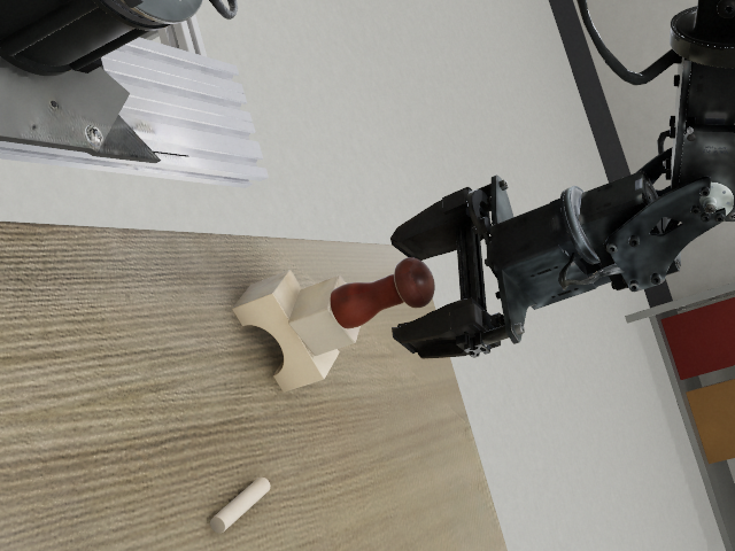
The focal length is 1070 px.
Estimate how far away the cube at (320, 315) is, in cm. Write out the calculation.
Real size ≈ 4.0 cm
Edge pixels: (310, 285), (332, 349)
Apparent size = √((332 − 310)² + (349 − 285)²) = 68 px
Distance from the camera = focal length × real size ÷ apparent size = 1070 × 4.0 ÷ 68 = 62.9 cm
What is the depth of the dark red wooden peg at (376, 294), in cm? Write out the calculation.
Real size ≈ 5.9 cm
Edge pixels: (331, 309), (432, 276)
Apparent size = √((432 − 331)² + (309 − 276)²) = 106 px
Distance from the camera = focal length × real size ÷ apparent size = 1070 × 5.9 ÷ 106 = 59.6 cm
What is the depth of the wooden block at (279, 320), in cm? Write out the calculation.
Real size ≈ 6.7 cm
Edge pixels: (257, 282), (315, 382)
Apparent size = √((315 − 257)² + (382 − 282)²) = 116 px
Distance from the camera = focal length × real size ÷ apparent size = 1070 × 6.7 ÷ 116 = 61.8 cm
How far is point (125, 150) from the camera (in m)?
0.561
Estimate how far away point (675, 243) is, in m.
0.499
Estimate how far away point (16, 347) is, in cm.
46.0
